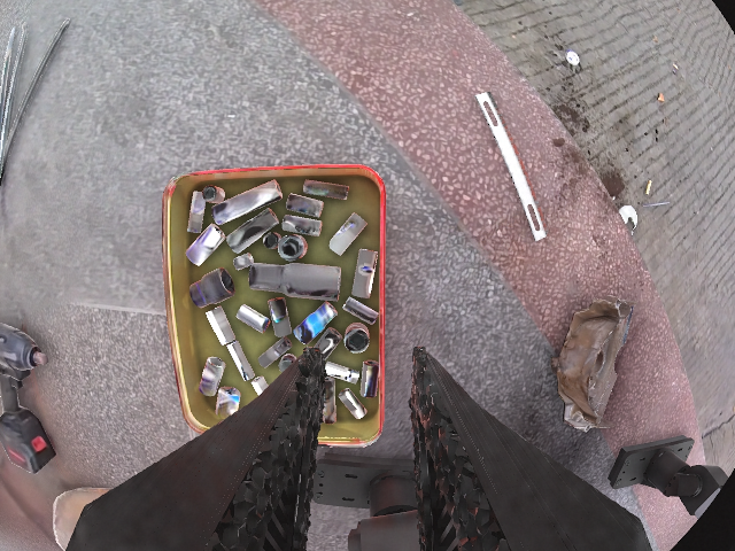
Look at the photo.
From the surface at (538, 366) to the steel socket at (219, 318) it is 37.7 cm.
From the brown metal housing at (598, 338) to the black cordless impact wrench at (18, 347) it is 77.6 cm.
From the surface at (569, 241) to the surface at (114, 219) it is 56.1 cm.
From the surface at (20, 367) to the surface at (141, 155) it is 38.3 cm.
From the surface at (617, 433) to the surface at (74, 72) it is 99.1 cm.
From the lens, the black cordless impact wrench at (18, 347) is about 33.0 cm away.
